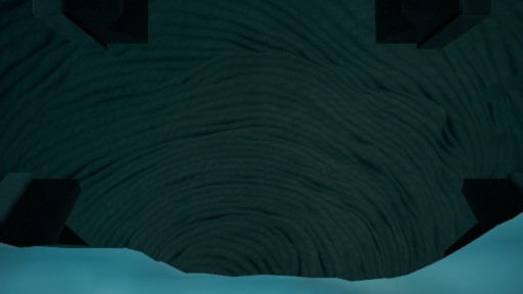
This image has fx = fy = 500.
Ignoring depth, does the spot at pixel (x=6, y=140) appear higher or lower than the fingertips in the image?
The spot at pixel (x=6, y=140) is higher in the image.
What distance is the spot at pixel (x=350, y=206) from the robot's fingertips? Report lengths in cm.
Distance from the fingertips to the spot at pixel (x=350, y=206): 10.7 centimetres.
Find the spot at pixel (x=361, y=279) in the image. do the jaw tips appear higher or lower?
In the image, the jaw tips appear higher than the spot at pixel (x=361, y=279).
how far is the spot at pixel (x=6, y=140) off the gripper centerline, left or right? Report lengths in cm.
I need to move sideways to line up with the spot at pixel (x=6, y=140), and the move is 5.4 centimetres to the left.
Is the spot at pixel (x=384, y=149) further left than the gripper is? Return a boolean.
false
